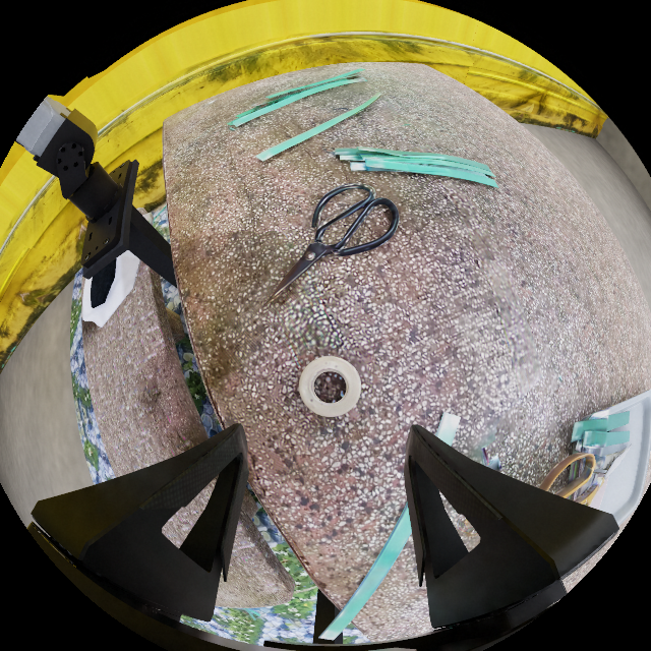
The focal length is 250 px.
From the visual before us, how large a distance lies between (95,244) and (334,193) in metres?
0.296

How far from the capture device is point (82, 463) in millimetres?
710

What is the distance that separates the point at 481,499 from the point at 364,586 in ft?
0.690

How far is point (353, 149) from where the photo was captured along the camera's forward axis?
0.811 ft

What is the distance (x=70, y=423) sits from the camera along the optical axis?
0.770 metres

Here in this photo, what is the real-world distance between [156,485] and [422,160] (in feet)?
1.142

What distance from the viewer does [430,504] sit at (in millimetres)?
66

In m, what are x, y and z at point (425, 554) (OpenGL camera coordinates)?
(0.032, -0.074, -0.052)

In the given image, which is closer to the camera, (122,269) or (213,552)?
(213,552)

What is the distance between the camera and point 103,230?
0.207m

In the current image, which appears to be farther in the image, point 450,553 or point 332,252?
point 332,252

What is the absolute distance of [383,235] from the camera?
209mm

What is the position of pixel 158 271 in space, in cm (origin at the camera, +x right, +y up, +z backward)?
(-31.3, 10.2, -38.5)

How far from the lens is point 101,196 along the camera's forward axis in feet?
0.637

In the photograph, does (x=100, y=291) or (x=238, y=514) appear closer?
(x=238, y=514)

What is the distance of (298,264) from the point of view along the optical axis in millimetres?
205

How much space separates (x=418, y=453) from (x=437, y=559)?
0.041 m
